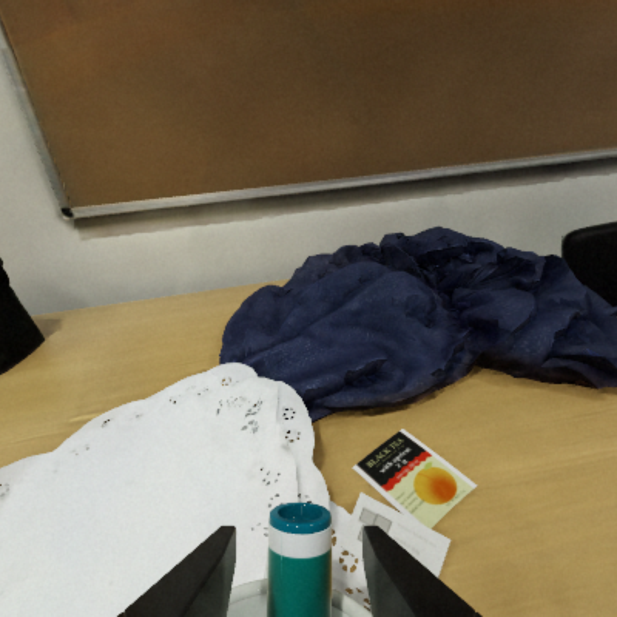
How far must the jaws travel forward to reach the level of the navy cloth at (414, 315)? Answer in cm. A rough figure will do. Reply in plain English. The approach-axis offset between the TCP and the navy cloth at (414, 315) is 25 centimeters.
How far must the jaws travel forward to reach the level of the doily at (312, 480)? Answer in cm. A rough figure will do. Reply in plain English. The approach-axis offset between the TCP and the doily at (312, 480) is 13 centimeters.
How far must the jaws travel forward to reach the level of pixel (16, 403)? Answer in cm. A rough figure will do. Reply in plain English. The approach-axis offset between the TCP and pixel (16, 403) is 27 centimeters.
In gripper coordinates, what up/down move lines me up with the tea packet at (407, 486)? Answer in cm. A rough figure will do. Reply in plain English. In the end effector's frame, the vertical correction needed to align with the tea packet at (407, 486) is 5 centimeters down.
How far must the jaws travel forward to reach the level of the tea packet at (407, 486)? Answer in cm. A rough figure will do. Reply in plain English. The approach-axis offset between the TCP and the tea packet at (407, 486) is 13 centimeters.
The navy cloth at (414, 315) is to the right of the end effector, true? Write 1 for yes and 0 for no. 1
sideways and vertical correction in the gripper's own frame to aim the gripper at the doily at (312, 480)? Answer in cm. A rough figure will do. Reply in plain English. The sideways and vertical offset from the gripper's axis to the doily at (312, 480) is 1 centimeter to the right and 5 centimeters down.
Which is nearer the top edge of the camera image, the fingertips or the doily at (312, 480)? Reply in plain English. The doily at (312, 480) is nearer the top of the camera image than the fingertips.
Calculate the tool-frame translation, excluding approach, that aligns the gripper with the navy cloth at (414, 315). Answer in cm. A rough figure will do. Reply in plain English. In the gripper frame, pointing the fingers straight at the navy cloth at (414, 315) calls for a shift of 13 centimeters to the right and 7 centimeters up.
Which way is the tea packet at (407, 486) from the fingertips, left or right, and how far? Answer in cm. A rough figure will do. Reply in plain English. The side offset from the fingertips to the tea packet at (407, 486) works out to 8 centimeters to the right.
